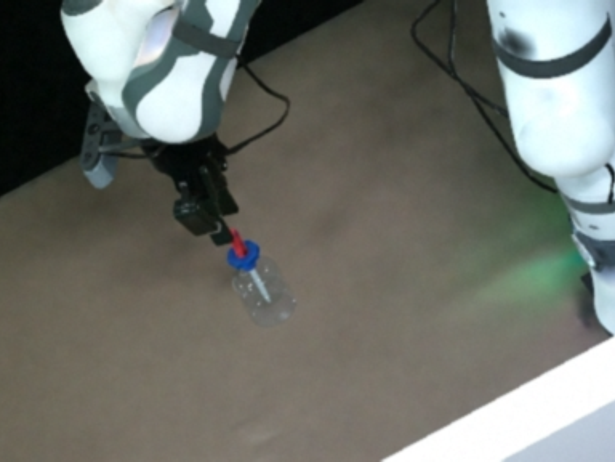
The distance between the lens and the clear bottle @ (265, 276) is 321 cm.
In this image, the depth of the spot at (407, 222) is roughly 329 cm.
Looking through the camera, the spot at (518, 206) is about 324 cm away.
Relative to the camera, the spot at (399, 145) sits at a depth of 338 cm.
The distance from the camera to the spot at (434, 326) comes out to 317 cm.
From the viewpoint of this photo, the spot at (524, 66) is 275 cm away.
The depth of the spot at (327, 379) is 317 cm.
The distance from the camera to the spot at (212, 376) is 323 cm.
